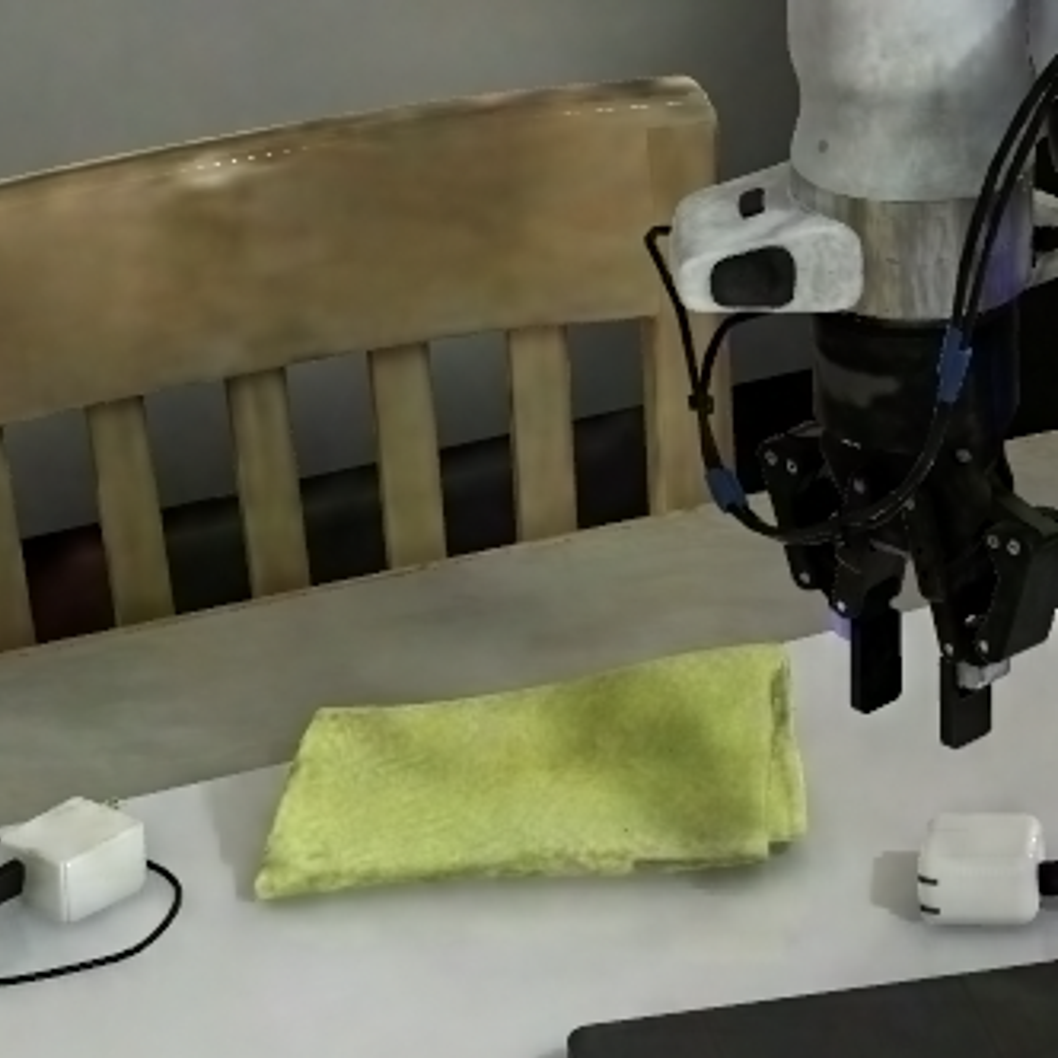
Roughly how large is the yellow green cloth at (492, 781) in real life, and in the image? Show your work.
Physical span ≈ 20.3 cm
Edge pixels: (281, 804), (795, 749)
Apparent span = √((795 − 281)² + (804 − 749)²) = 517 px
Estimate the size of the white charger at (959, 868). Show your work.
Physical span ≈ 4.6 cm
Edge pixels: (917, 868), (1038, 868)
Apparent span = 1038 − 917 = 121 px
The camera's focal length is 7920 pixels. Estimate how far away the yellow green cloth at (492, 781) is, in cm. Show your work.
Distance from the camera = focal length × physical span ÷ apparent span = 7920 × 20.3 ÷ 517 = 311.0 cm
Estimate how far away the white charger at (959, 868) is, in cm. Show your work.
Distance from the camera = focal length × physical span ÷ apparent span = 7920 × 4.6 ÷ 121 = 301.1 cm
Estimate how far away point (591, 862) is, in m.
3.096
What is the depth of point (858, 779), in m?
3.156
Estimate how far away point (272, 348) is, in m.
3.473
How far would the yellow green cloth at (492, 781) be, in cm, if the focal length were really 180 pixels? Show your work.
Distance from the camera = focal length × physical span ÷ apparent span = 180 × 20.3 ÷ 517 = 7.1 cm
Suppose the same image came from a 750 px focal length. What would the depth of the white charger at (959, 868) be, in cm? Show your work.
Distance from the camera = focal length × physical span ÷ apparent span = 750 × 4.6 ÷ 121 = 28.5 cm
